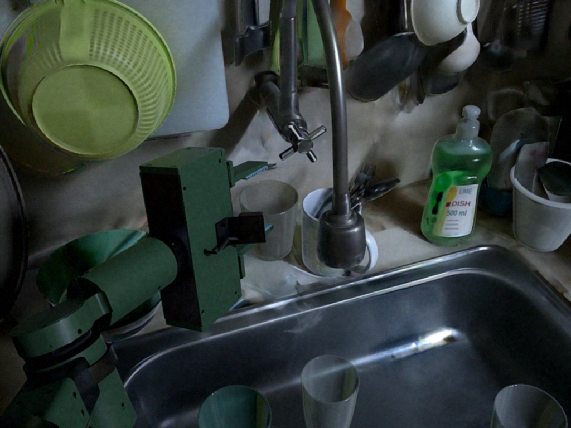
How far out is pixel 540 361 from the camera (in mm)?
770

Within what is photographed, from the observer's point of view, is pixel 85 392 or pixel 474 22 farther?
pixel 474 22

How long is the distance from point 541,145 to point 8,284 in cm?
74.7

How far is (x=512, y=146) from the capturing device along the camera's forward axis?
83.8cm

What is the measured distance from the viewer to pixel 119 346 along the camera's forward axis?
70.8 cm

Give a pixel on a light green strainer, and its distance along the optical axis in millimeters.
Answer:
[96,68], 562 millimeters

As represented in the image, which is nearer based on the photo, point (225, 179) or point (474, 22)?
point (225, 179)

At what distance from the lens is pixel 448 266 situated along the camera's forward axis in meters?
0.820

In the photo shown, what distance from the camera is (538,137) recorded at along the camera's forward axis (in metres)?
0.857

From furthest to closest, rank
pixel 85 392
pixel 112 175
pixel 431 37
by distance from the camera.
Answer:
1. pixel 112 175
2. pixel 431 37
3. pixel 85 392

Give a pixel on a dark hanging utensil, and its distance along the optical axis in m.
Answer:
[253,33], 0.681 m

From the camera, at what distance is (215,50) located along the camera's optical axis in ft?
2.159

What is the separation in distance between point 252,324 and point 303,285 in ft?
0.321

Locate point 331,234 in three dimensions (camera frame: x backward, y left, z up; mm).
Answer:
(-569, -46, -20)

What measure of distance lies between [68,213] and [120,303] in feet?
1.383

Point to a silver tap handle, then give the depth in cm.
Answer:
[304,147], 65.3 cm

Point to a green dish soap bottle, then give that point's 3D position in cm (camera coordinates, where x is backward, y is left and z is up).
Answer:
(454,184), at (-78.5, -23.3, 4.0)

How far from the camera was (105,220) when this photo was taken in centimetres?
81.8

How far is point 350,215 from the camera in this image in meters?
0.574

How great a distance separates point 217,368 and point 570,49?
74.6 cm

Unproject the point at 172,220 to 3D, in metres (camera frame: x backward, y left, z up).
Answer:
(-0.486, 0.097, -0.006)

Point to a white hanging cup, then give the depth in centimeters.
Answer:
[438, 23], 69.4 centimeters

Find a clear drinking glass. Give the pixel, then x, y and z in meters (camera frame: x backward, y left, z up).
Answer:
(335, 400), at (-0.751, -0.066, -0.246)
